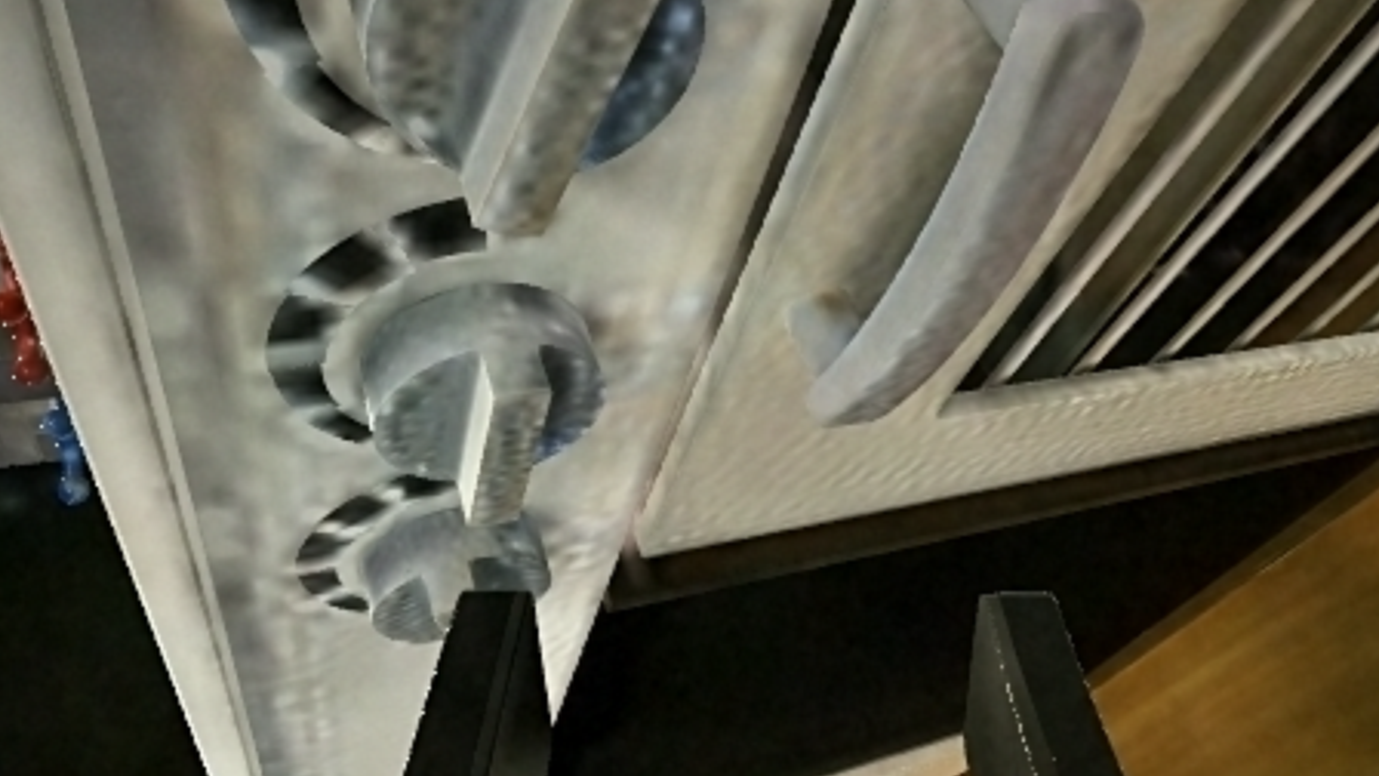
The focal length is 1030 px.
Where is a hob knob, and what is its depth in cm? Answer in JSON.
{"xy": [549, 10], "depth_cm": 10.6}
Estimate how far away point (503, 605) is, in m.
0.10
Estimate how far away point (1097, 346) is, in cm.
29.1
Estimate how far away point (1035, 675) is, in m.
0.09
